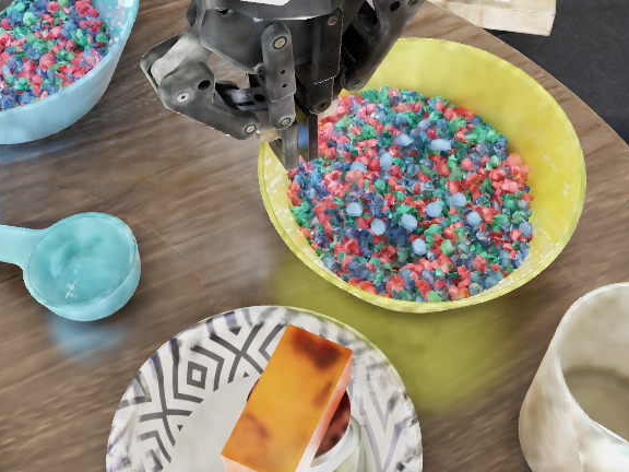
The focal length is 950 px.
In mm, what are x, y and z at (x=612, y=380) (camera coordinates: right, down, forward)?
(160, 78, 508)

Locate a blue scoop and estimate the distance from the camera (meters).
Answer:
(68,273), 0.551 meters

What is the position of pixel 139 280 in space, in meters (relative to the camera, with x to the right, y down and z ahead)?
(-0.101, 0.025, 0.554)

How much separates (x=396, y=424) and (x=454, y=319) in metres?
0.09

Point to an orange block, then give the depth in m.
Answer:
[316,368], 0.373 m

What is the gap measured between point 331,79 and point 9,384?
0.25 metres

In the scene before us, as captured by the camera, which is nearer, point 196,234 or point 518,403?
point 518,403

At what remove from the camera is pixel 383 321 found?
1.764ft

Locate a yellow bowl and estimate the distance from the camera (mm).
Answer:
[560, 198], 516 mm

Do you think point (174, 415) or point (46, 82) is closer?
point (174, 415)

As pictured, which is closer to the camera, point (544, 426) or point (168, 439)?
point (544, 426)

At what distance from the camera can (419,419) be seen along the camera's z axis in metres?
0.51

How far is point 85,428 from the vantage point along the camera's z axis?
509 mm

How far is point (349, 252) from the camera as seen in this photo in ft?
1.74

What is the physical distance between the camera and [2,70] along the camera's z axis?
60.4 centimetres

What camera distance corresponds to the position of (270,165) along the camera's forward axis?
0.52 m

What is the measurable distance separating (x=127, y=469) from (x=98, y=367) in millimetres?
85

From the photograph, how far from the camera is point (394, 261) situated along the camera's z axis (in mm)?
541

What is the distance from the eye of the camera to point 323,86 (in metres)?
0.44

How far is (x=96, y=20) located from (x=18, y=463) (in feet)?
0.96
